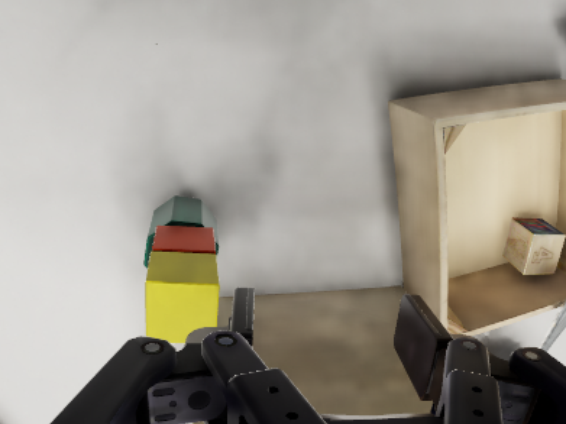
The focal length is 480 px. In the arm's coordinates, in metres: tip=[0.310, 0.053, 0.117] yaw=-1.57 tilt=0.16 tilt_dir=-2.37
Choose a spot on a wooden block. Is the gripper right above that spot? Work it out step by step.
Wooden block: at (524, 242)
Where the gripper would land: (278, 202)
Gap right in the picture ~ 0.161 m
Gap up in the picture ~ -0.011 m
Picture right, in the arm's axes = (cos(yaw), sin(yaw)) = (cos(-1.57), sin(-1.57)) = (0.001, -1.000)
Picture up, in the arm's axes = (-sin(yaw), cos(yaw)) = (1.000, 0.001)
Move = gap right * picture right + gap up * picture up = 0.161 * (0.001, -1.000) + (-0.011) * (1.000, 0.001) = (-0.011, -0.161) m
Target = tip + move = (0.310, 0.053) + (-0.011, -0.161) = (0.299, -0.108) m
Distance to move = sqrt((-0.011)**2 + (-0.161)**2) = 0.161 m
Lined up (within 0.02 m)? 0.161 >= 0.02, so no
